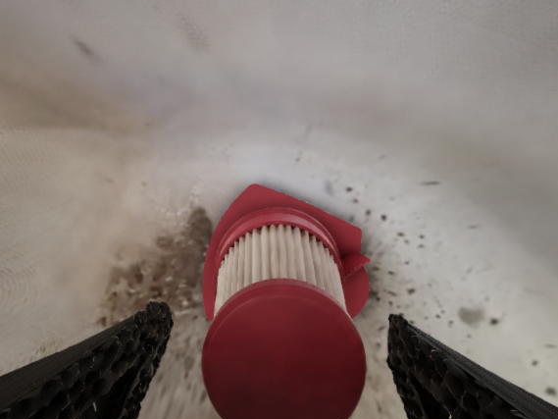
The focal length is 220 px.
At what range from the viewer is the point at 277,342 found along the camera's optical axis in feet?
0.212

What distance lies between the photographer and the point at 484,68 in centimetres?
7.0

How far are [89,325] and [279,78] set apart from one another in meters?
0.200

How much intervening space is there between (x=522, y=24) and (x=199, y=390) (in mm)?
228

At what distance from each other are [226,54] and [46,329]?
19.5 centimetres

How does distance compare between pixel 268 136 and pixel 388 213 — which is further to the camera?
pixel 388 213

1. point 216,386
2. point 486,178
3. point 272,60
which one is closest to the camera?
point 216,386

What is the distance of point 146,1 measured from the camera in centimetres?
6.6

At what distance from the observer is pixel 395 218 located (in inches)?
6.46

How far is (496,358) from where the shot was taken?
0.167 metres

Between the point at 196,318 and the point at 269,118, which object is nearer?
the point at 269,118

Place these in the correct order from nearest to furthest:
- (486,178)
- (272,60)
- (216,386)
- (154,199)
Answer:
1. (216,386)
2. (272,60)
3. (486,178)
4. (154,199)

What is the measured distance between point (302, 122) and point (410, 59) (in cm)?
5.9

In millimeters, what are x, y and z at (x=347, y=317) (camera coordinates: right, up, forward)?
(19, -31, 66)

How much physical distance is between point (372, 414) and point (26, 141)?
27.3 centimetres

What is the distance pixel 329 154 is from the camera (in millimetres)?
149

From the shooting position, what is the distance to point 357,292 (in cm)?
15.9

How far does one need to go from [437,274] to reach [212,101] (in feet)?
0.619

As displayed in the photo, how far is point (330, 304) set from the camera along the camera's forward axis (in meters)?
0.065

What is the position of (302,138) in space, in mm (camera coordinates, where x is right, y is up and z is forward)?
(14, 45, 141)

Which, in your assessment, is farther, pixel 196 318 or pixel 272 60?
pixel 196 318

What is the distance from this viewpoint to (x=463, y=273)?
0.165 metres

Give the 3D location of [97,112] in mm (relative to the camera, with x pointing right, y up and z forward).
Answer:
(-102, 55, 117)
